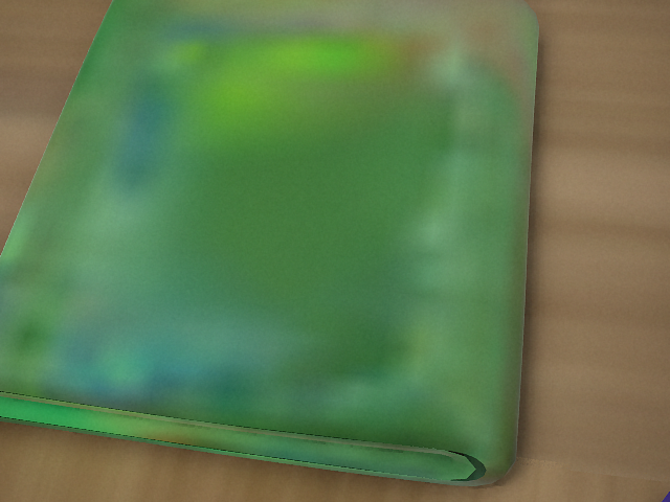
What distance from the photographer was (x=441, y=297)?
1.139 feet

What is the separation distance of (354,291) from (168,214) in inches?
2.31

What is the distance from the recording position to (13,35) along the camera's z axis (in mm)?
465

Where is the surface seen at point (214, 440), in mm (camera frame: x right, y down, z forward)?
(-31, 49, 351)

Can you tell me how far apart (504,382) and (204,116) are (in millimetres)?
120

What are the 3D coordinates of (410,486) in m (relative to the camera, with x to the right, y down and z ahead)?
(0.019, 0.060, 0.348)

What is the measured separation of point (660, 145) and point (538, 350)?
0.081m

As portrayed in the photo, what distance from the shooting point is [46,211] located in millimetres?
378

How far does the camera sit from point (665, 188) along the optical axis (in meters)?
0.396

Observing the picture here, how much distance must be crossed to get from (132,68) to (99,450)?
11.6 centimetres

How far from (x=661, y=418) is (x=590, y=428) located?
18mm

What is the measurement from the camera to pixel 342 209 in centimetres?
36.8

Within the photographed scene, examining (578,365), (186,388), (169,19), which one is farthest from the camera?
(169,19)

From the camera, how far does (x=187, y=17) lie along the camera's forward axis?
16.46 inches

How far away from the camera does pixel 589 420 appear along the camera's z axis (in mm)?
353

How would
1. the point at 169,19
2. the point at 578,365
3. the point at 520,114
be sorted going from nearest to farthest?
the point at 578,365 < the point at 520,114 < the point at 169,19

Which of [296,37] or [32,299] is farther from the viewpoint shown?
[296,37]

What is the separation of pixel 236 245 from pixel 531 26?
4.63 inches

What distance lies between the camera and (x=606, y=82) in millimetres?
423

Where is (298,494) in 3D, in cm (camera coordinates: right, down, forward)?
(-0.9, 6.2, 35.0)

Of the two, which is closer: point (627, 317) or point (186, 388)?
point (186, 388)

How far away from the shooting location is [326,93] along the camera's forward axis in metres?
0.394

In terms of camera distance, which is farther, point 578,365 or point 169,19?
point 169,19
